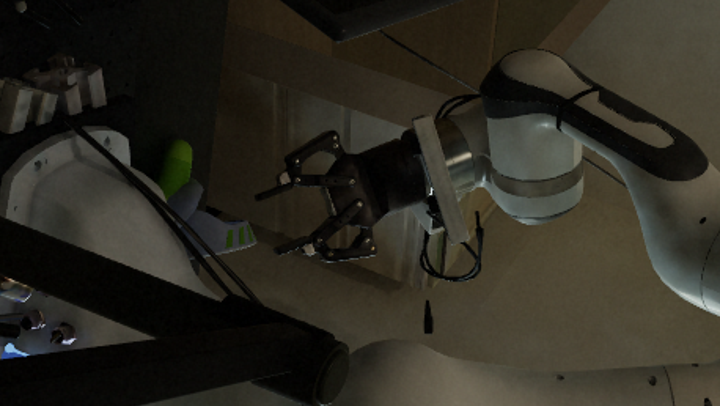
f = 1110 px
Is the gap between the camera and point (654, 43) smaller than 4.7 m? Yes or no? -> Yes.
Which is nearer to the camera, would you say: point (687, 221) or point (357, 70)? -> Point (687, 221).
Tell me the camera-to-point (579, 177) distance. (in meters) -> 1.155 m.
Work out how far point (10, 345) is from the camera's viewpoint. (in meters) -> 0.892 m.
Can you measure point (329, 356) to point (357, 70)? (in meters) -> 1.328 m.
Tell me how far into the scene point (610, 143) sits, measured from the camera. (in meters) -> 1.024 m.
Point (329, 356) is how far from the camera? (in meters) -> 0.506 m.
